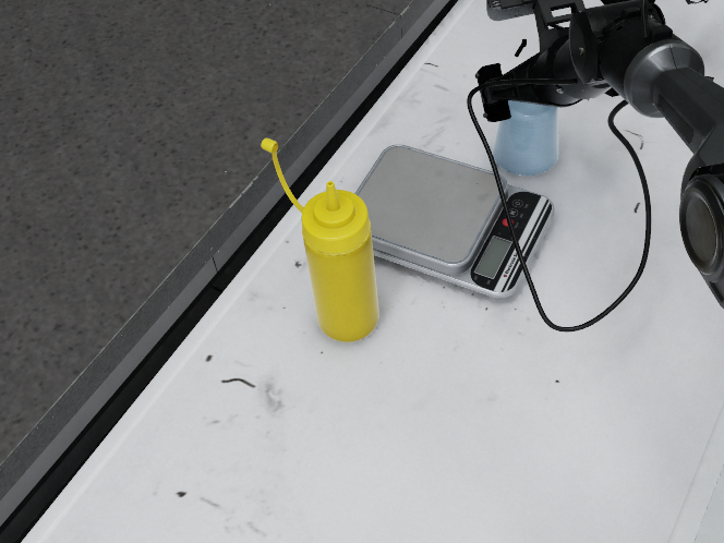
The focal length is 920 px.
What's the spatial distance between the yellow squeeze bottle cap at pixel (349,224) and point (208,454)? Say it as you would aloud. Two hundred fifty-seven millimetres
Point (73,238) and point (255,101): distance? Say it as you would aloud. Two hundred fifty-two millimetres
Does the yellow squeeze bottle cap at pixel (349,224) sit beyond the 500 millimetres mark from the camera? Write 1 for yes and 0 for no. 1
